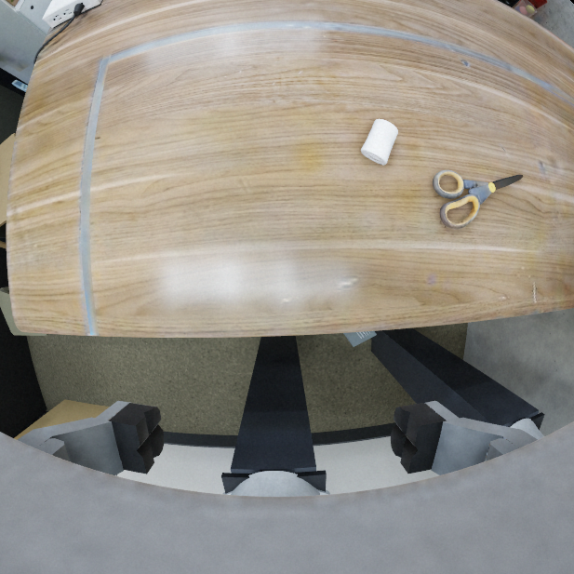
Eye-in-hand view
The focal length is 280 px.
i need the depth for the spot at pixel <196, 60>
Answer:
30.6 cm
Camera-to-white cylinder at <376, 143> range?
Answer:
30.4 cm
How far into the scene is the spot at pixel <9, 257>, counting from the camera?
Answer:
33.3 cm
